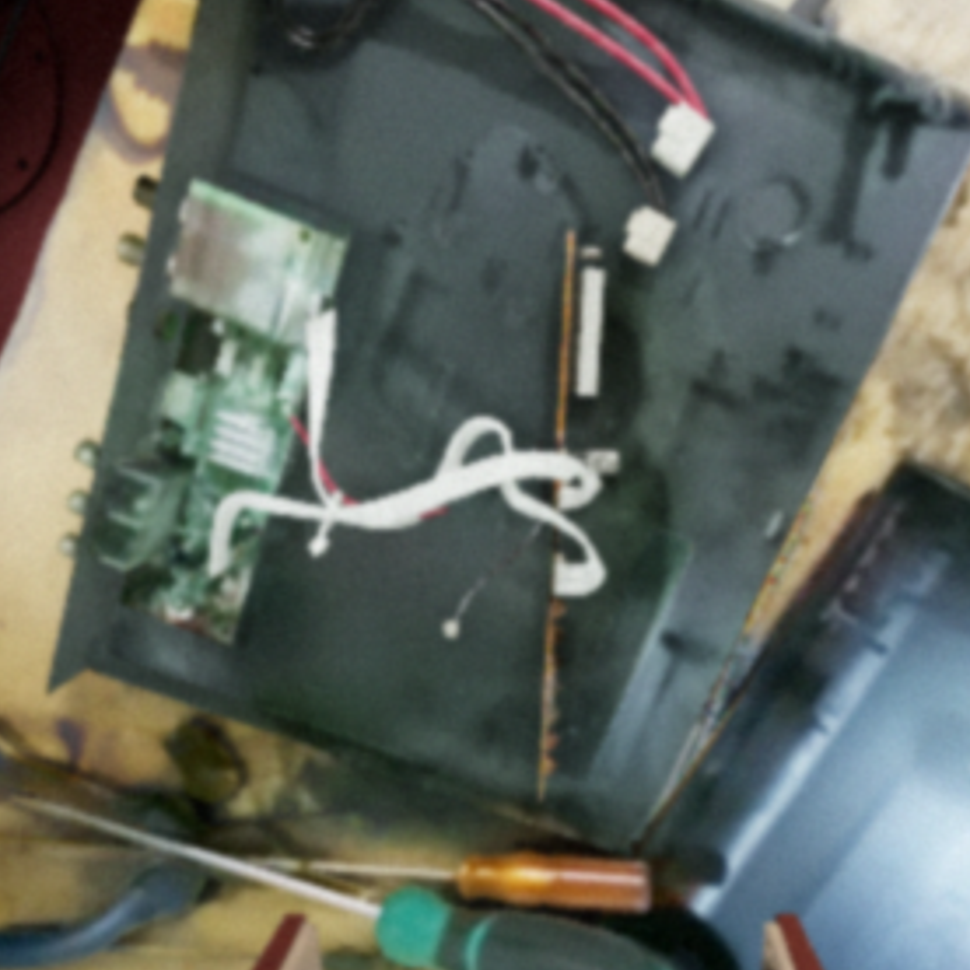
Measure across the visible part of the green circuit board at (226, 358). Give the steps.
True size: about 14.9 cm
Opposite edges: (149, 615), (276, 193)
Size in pixels = sqrt((276 - 149)^2 + (615 - 193)^2) = 441 px
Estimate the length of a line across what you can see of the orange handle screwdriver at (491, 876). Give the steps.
True size: about 16.2 cm
Opposite edges: (235, 859), (651, 887)
Size in pixels = sqrt((651 - 235)^2 + (887 - 859)^2) = 417 px
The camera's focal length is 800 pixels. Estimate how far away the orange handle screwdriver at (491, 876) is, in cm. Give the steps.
Depth = focal length * true size / size in pixels = 800 * 16.2 / 417 = 31.1 cm
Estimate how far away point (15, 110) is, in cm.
67.9
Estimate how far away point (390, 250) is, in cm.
25.4
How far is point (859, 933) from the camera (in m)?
0.289
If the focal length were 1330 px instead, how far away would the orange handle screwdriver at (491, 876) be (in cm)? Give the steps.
Depth = focal length * true size / size in pixels = 1330 * 16.2 / 417 = 51.7 cm
